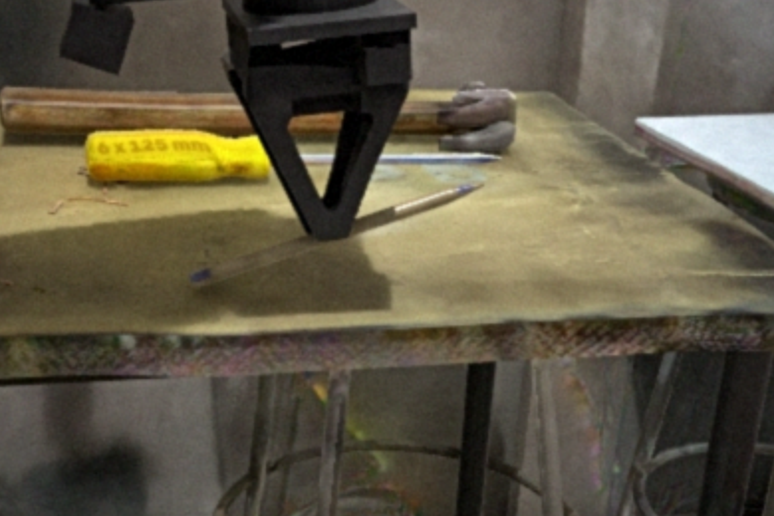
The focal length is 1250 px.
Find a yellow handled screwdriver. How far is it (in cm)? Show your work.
Position in the image: (147, 163)
Edges: (178, 131), (178, 180)
Size in pixels = 180 - 131 = 49 px
True size ≈ 2.7 cm
Depth = focal length × true size / size in pixels = 1250 × 2.7 / 49 = 68.9 cm
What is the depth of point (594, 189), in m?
0.72
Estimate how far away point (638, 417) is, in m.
1.68
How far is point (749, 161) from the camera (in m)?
1.25
